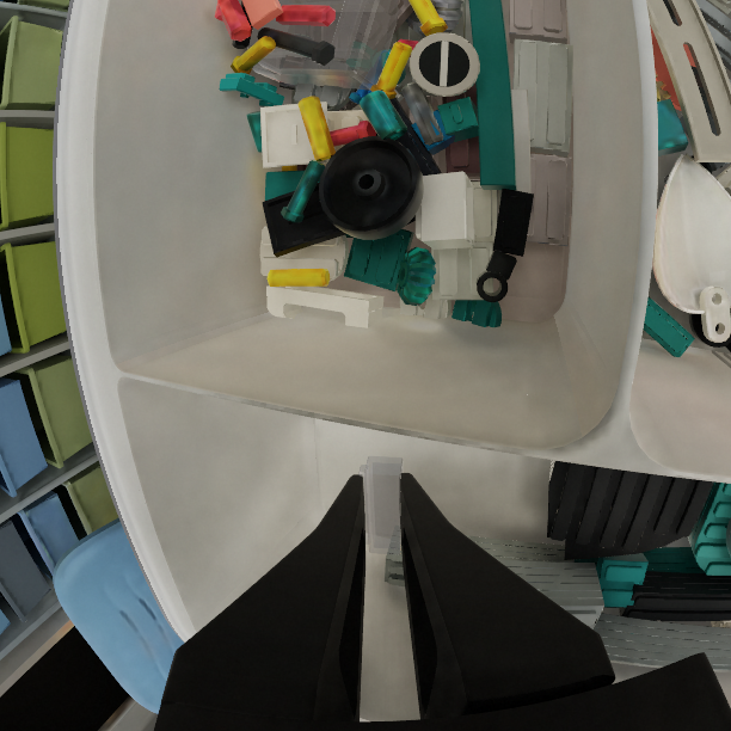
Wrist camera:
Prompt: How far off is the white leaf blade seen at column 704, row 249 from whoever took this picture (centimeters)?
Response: 8.0

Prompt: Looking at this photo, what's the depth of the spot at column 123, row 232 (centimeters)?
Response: 7.4

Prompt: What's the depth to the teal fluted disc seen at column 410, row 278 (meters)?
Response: 0.101

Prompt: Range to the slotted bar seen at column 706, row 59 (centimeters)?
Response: 5.8

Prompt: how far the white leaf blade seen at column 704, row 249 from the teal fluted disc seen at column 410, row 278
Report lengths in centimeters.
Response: 8.0

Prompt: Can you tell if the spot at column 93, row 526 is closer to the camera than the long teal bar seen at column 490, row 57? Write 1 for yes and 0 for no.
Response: 0

